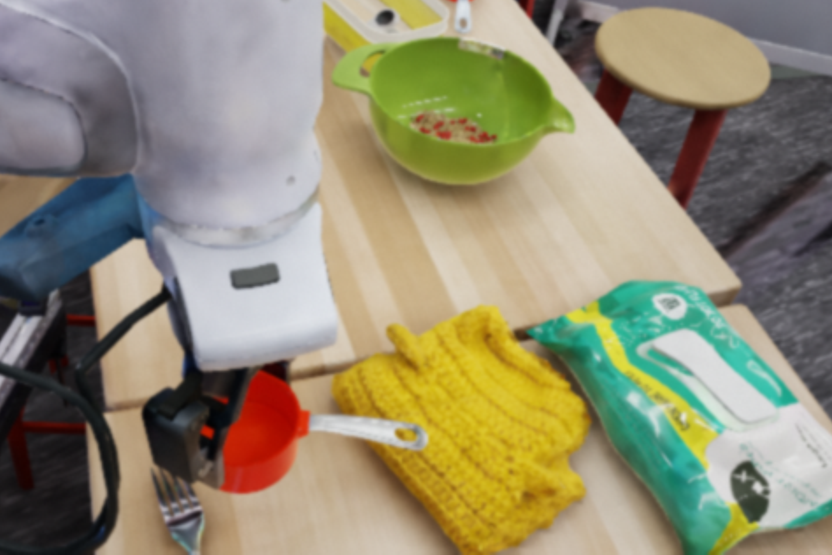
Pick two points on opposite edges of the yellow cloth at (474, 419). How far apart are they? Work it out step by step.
Real size ~ 18.4 cm
Opposite edges: (392, 323), (557, 516)
Size in the image = sqrt((557 - 392)**2 + (516 - 323)**2) = 254 px
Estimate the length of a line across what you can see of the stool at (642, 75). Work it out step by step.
Real size ~ 29.2 cm
Opposite edges: (595, 43), (721, 128)
Size in the image = sqrt((721 - 595)**2 + (128 - 43)**2) = 152 px
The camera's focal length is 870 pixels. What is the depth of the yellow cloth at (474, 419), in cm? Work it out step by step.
Depth = focal length * real size / size in the image = 870 * 18.4 / 254 = 63.0 cm
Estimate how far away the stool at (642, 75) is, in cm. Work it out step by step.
Depth = focal length * real size / size in the image = 870 * 29.2 / 152 = 167.1 cm
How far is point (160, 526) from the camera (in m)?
0.615
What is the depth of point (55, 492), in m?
1.666
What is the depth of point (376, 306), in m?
0.777
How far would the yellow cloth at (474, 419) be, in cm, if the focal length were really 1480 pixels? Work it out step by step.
Depth = focal length * real size / size in the image = 1480 * 18.4 / 254 = 107.2 cm
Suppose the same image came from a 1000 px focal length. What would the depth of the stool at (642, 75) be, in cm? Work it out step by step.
Depth = focal length * real size / size in the image = 1000 * 29.2 / 152 = 192.1 cm
